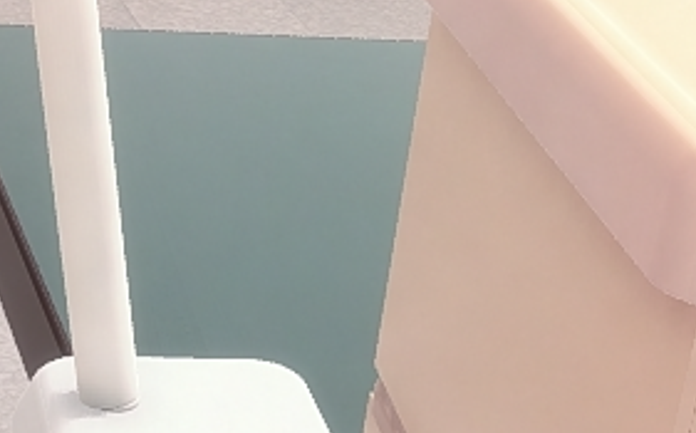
Check whether the point at column 243, row 105 lies at a greater depth than the point at column 682, row 248. Answer in JSON.
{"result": true}
Depth to the point at column 30, row 253, please. (Unit: mm) Answer in JSON.
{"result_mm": 601}
So how far away from us is the point at column 211, row 92 in this picture? (Unit: mm) Answer in JSON.
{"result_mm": 762}
How much further away from here is the point at column 276, row 243 than the point at column 127, row 407? (Unit: mm) Answer in JSON.
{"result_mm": 165}
What is the depth value of the point at column 622, row 132? (Unit: mm) Answer in JSON.
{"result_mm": 246}
The point at column 127, row 407 and the point at column 682, row 248: distance? (Unit: mm) Answer in JSON.
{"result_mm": 258}
The point at column 622, row 132 and the point at column 276, row 243: distance? (Unit: mm) Answer in JSON.
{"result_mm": 393}
